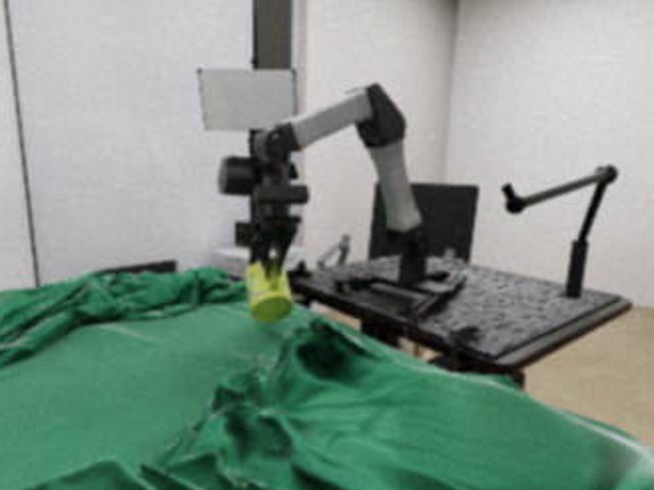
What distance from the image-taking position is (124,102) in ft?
6.335

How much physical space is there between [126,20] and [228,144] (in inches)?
29.67

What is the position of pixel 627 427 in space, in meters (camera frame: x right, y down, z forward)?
(1.287, 0.789, 1.905)

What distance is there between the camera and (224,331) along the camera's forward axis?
0.868 m

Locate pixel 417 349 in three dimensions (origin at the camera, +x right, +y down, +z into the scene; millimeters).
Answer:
(442, 521, 2147)

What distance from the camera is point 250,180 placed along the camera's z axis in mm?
776

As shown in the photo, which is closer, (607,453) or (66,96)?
(607,453)

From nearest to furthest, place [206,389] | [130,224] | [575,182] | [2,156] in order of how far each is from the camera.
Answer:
1. [206,389]
2. [575,182]
3. [2,156]
4. [130,224]

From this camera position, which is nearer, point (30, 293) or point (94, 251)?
point (30, 293)

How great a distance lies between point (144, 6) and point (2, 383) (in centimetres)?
188.6

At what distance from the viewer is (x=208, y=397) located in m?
0.616

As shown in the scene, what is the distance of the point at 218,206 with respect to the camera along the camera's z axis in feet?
7.926

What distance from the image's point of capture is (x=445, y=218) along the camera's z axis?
221.6 centimetres

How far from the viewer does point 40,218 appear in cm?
171.5

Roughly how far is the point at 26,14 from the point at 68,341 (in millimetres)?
1483

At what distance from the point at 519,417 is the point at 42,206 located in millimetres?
1880

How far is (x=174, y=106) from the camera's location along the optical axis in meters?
2.129
